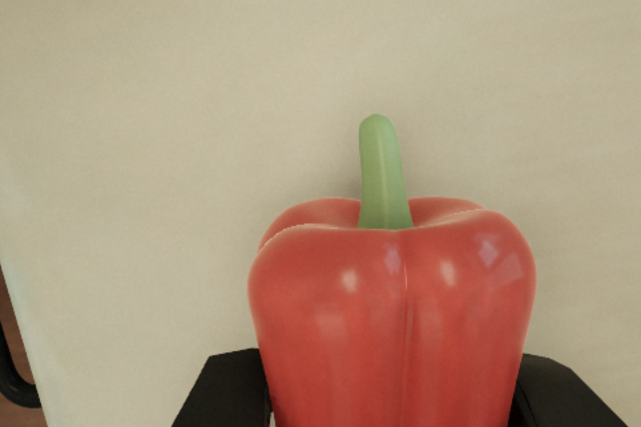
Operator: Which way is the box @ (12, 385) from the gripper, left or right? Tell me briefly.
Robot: Left, that's it.
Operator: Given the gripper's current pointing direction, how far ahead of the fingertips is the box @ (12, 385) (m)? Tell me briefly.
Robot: 0.049m from the fingertips.
